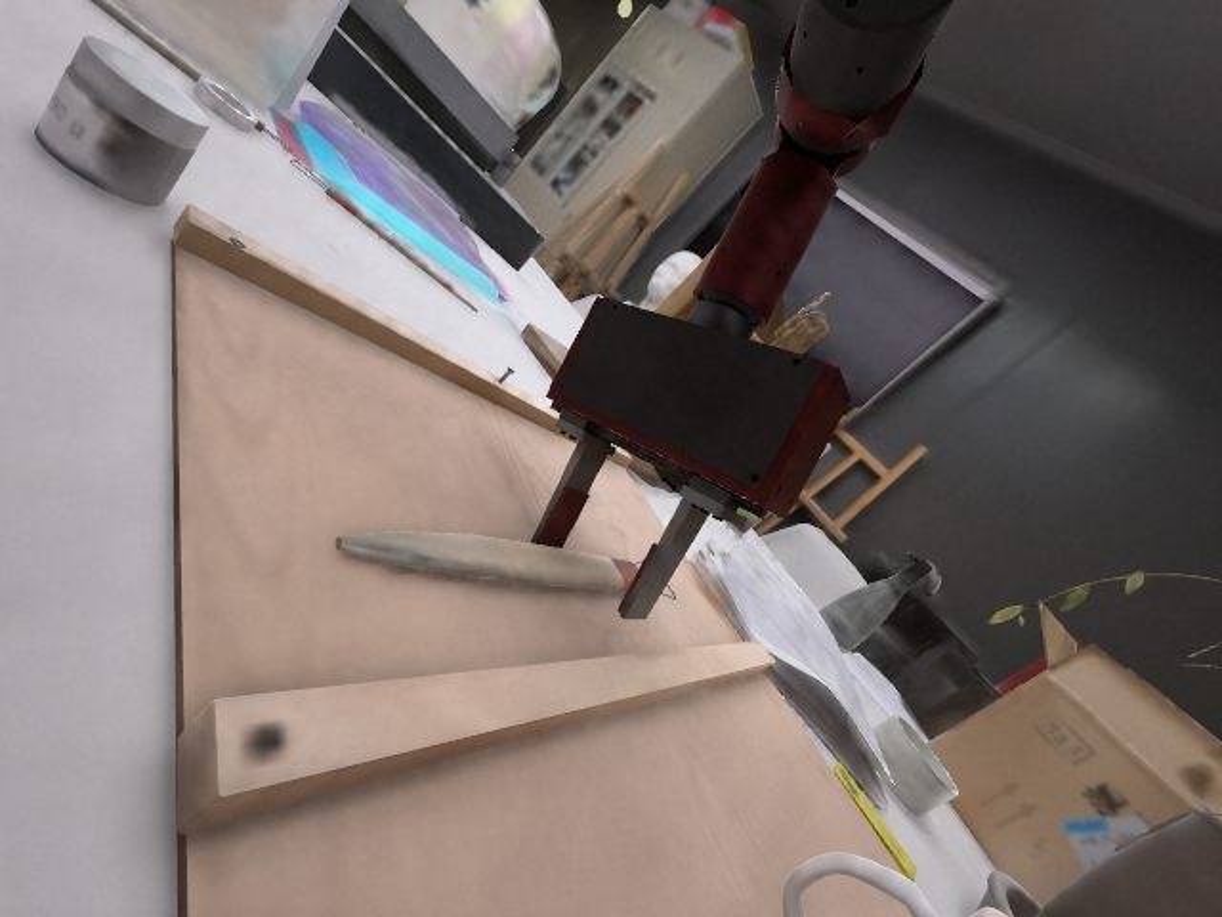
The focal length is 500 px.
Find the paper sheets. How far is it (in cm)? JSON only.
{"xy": [779, 600], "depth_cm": 65.8}
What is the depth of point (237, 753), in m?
0.111
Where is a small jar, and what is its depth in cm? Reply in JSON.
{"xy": [92, 138], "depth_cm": 23.3}
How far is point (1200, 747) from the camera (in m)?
0.554
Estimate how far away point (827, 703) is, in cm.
52.5
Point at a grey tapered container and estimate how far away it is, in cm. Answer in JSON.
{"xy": [875, 606], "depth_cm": 86.7}
